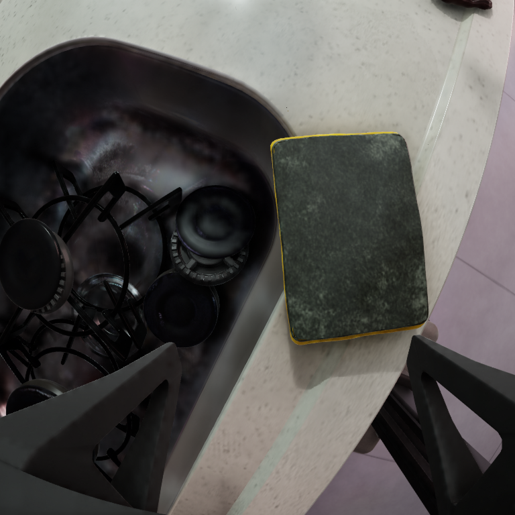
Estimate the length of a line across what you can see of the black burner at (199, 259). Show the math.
Actual size: about 6.8 cm
Edges: (170, 254), (243, 267)
Size in pixels = sqrt((243 - 170)^2 + (267 - 254)^2) = 74 px
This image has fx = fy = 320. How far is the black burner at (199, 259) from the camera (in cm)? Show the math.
Distance from the camera = focal length * actual size / size in pixels = 320 * 6.8 / 74 = 29.4 cm
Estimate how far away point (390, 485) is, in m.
1.050
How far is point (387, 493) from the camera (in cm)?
105.1
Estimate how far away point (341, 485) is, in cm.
103.6
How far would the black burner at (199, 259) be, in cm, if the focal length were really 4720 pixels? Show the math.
Distance from the camera = focal length * actual size / size in pixels = 4720 * 6.8 / 74 = 433.7 cm
